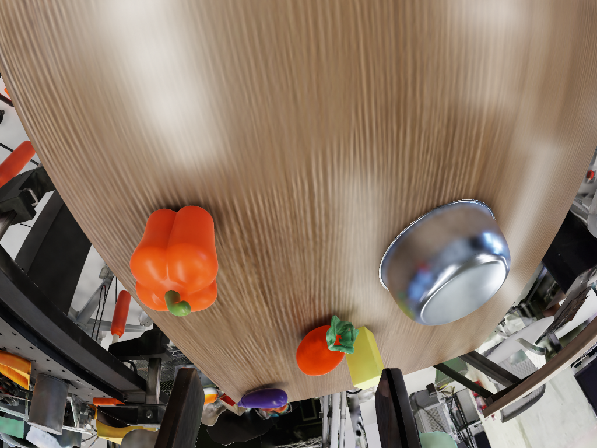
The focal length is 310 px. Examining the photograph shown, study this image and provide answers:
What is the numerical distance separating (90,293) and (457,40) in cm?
159.9

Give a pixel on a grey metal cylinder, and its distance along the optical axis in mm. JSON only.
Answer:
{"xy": [39, 414], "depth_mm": 202}

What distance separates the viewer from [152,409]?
0.935ft

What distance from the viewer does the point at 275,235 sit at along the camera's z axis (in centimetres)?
20.5

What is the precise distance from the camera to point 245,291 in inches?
9.49

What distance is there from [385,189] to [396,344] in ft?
0.854

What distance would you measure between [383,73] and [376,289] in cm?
18.8

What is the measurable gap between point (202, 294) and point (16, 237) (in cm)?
140.5

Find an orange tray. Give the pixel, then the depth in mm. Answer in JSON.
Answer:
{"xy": [19, 366], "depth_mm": 202}

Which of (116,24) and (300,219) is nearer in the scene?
(116,24)

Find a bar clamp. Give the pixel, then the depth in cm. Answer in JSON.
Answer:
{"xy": [145, 415], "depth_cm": 28.0}

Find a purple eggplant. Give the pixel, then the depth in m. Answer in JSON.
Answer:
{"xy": [252, 401], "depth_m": 0.382}

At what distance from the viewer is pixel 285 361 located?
346mm

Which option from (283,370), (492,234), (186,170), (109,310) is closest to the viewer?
(186,170)

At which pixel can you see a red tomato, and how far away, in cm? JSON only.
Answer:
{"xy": [323, 345], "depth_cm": 26.5}

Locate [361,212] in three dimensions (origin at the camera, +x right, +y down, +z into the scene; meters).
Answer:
(0.042, -0.008, 0.204)

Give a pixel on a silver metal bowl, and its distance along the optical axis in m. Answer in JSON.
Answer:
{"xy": [441, 261], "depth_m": 0.194}

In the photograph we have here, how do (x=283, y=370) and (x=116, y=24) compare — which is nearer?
(x=116, y=24)

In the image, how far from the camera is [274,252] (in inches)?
8.51

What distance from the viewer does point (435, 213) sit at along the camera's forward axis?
0.211 meters

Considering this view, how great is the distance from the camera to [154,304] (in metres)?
0.140

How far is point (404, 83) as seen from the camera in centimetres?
14.7

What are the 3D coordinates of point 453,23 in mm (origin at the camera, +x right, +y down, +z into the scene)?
(82, -105, 125)
